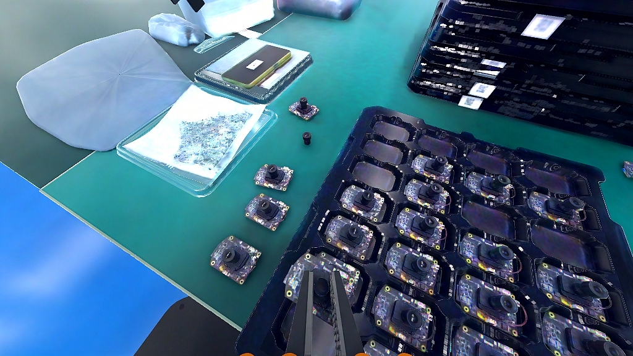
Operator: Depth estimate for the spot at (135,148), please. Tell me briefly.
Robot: About 12.0 inches from the camera.
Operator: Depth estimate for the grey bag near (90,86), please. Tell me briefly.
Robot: About 16.1 inches from the camera.
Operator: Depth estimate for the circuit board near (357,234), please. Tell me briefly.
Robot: About 8.2 inches from the camera.
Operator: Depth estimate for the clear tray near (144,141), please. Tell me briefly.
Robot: About 12.4 inches from the camera.
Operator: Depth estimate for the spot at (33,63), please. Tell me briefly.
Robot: About 19.0 inches from the camera.
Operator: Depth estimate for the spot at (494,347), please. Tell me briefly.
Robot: About 6.9 inches from the camera.
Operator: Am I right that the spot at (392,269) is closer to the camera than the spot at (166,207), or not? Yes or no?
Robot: Yes
